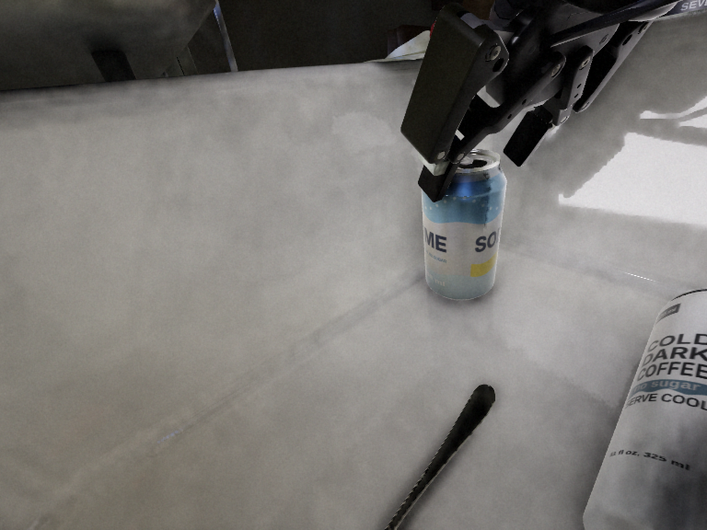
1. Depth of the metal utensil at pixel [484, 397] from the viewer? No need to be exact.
17 centimeters from the camera.
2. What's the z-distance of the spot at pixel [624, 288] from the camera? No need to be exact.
The depth is 22 centimeters.
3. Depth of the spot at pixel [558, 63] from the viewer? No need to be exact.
It's about 12 centimeters away.
